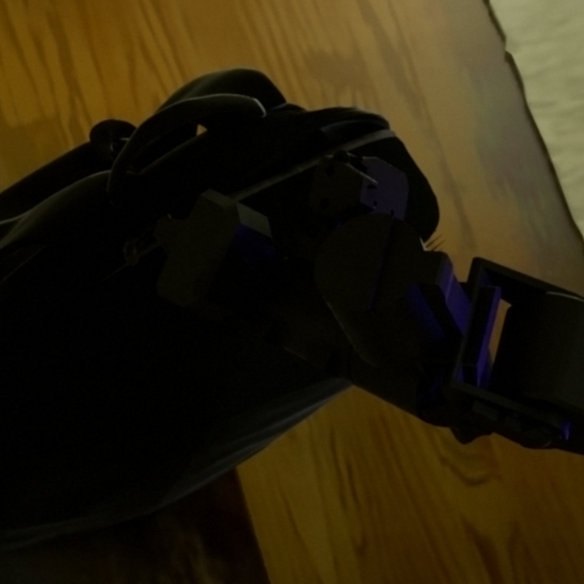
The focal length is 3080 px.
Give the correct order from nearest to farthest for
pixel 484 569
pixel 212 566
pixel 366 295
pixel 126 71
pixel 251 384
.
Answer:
pixel 366 295 < pixel 251 384 < pixel 212 566 < pixel 484 569 < pixel 126 71

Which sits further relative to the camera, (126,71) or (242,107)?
(126,71)

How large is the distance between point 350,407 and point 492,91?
0.381 m

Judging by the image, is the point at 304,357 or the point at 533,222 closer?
the point at 304,357

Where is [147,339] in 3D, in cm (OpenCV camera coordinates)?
(-8.5, 2.8, 180.8)

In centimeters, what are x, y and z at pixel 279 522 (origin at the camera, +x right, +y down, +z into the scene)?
(-1.2, 21.6, 288.8)

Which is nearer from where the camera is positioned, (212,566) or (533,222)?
(212,566)

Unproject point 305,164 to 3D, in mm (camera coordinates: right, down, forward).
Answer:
(8, -75, 1816)

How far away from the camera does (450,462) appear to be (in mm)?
2922

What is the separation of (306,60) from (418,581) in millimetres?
570

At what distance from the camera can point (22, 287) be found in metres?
1.737

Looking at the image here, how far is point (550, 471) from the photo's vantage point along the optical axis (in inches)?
115.04

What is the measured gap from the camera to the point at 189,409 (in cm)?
188.4

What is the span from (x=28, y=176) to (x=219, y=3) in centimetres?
101.2

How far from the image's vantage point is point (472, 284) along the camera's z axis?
1574 millimetres

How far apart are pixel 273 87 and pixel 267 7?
1365 millimetres

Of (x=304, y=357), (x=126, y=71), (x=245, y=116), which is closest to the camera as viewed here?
(x=304, y=357)

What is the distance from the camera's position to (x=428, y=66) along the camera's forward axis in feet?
10.223

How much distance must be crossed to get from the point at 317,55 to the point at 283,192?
1.323m

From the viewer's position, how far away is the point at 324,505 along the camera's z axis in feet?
9.507

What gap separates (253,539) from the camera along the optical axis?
2.059 meters

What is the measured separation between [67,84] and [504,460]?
1.927 feet

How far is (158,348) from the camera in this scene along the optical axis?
1.819 meters
